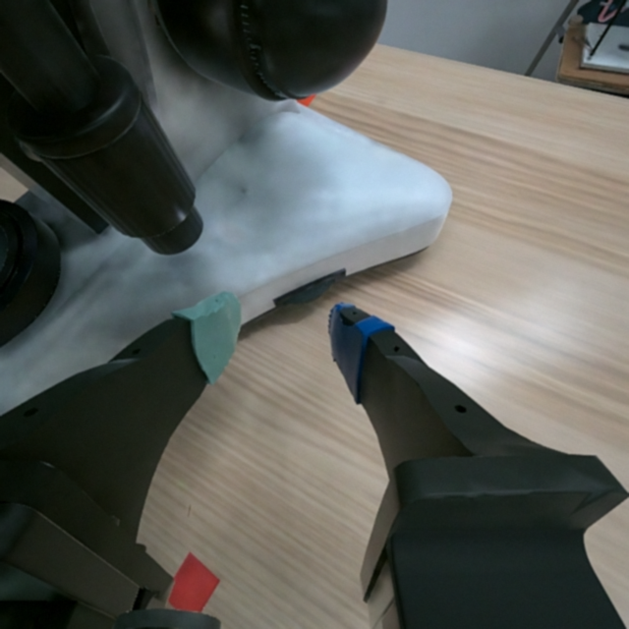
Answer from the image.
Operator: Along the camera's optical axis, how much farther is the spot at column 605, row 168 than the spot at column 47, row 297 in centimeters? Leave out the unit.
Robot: 9.2
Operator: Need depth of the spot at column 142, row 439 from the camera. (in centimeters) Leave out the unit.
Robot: 8.1
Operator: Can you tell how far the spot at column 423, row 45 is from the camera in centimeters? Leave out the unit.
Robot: 89.7
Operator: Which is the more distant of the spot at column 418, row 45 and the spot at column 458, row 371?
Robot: spot at column 418, row 45
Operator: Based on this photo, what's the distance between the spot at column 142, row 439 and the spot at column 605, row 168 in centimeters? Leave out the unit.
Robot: 30.0
